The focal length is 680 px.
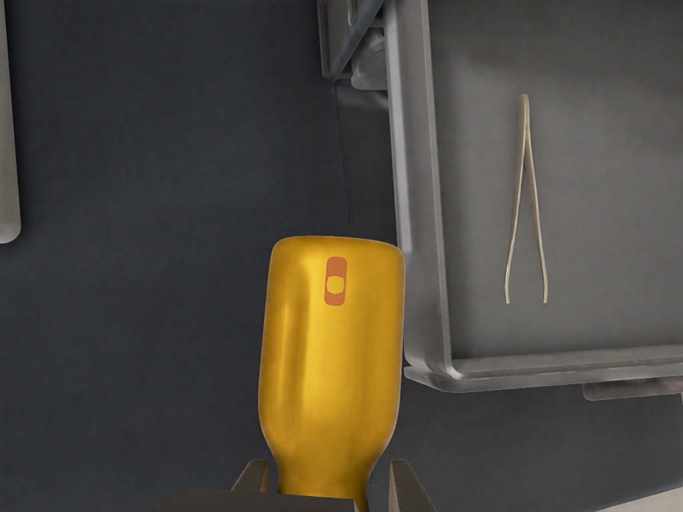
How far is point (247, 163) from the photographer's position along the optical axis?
0.849ft

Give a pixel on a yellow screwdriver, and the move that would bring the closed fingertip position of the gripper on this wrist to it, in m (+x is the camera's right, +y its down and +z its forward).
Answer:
[319, 324], offset (-0.002, -0.032, -0.010)

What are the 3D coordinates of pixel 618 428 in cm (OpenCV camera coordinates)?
(11.4, 7.1, 28.0)

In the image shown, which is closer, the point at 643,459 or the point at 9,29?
the point at 9,29

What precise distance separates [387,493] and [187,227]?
127 mm

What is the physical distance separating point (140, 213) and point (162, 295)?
31 millimetres

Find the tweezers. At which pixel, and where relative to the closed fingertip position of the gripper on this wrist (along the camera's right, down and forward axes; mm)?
(521, 134), offset (59, -82, 81)

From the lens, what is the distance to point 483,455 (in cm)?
26.9

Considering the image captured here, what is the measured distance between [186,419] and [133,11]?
0.153m

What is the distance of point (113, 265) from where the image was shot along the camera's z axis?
24.8 cm

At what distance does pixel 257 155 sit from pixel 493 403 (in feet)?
0.441

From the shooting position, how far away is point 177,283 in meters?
0.251

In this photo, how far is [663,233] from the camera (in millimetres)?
226

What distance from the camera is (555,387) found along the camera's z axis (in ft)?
0.907

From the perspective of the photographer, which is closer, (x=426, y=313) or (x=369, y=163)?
(x=426, y=313)

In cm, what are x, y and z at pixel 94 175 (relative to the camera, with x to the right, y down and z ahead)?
(-9.0, -2.9, 24.9)

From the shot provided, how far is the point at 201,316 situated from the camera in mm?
252

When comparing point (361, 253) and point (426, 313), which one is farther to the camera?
point (426, 313)

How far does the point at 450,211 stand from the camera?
213 millimetres
